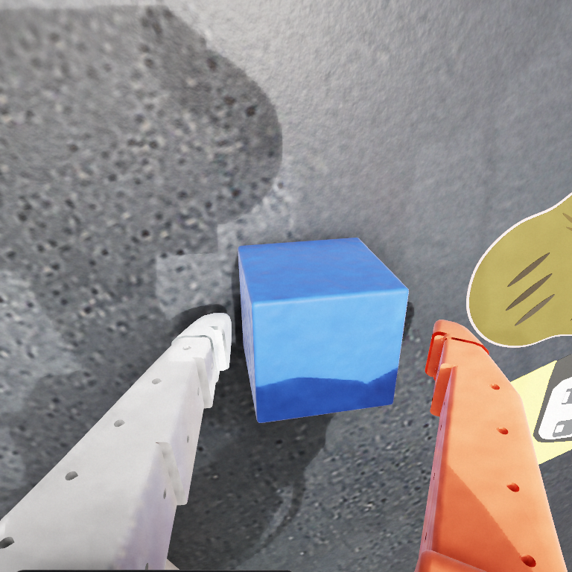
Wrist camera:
In camera coordinates, the surface at column 285, row 196 has a depth of 9.8 centimetres.
The surface at column 199, row 480 sits 13.3 centimetres from the camera.
Weighing the surface at column 505, row 316 against the surface at column 443, row 71 for camera distance, the nearer is the surface at column 443, row 71.
Straight-line distance, the blue cube at column 331, row 330 to the surface at column 443, row 71: 6.1 centimetres.
